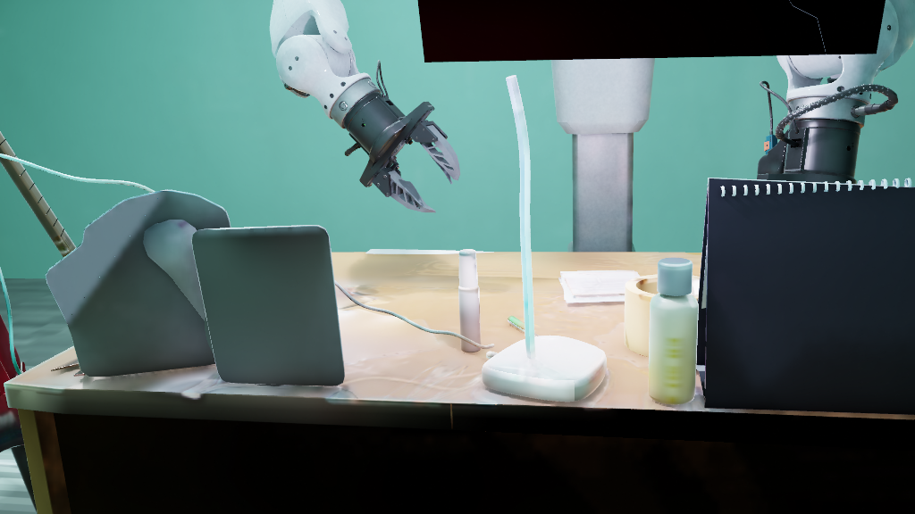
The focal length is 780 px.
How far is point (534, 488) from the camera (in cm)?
75.2
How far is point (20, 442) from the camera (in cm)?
131.1
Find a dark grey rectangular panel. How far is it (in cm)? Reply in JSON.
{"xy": [253, 318], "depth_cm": 73.2}
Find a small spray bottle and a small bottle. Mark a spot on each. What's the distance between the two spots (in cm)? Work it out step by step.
Small spray bottle: pixel (467, 313), depth ≈ 81.1 cm
Small bottle: pixel (673, 376), depth ≈ 67.2 cm
Gap in the image plane ≈ 18.0 cm
Depth gap = 81.1 - 67.2 = 13.9 cm
Distance = sqrt(gap in the image plane^2 + depth gap^2) = sqrt(18.0^2 + 13.9^2) = 22.7 cm
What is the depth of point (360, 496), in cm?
78.6
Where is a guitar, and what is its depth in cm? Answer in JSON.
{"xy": [47, 214], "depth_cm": 150.8}
